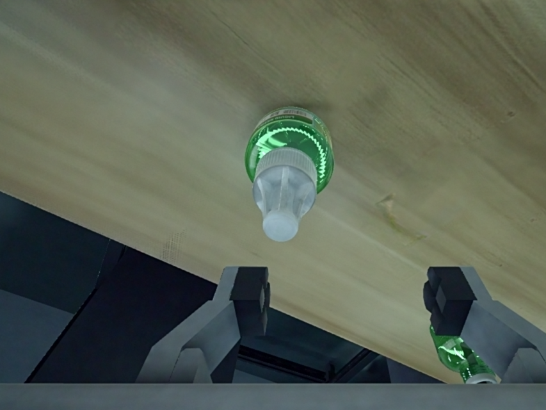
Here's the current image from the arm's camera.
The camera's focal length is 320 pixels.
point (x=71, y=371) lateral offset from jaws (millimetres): left 190
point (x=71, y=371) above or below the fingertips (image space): below
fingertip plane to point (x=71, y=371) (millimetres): 47
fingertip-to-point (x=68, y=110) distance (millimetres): 173
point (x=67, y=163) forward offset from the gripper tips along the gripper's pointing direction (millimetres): 87
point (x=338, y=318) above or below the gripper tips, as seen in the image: below
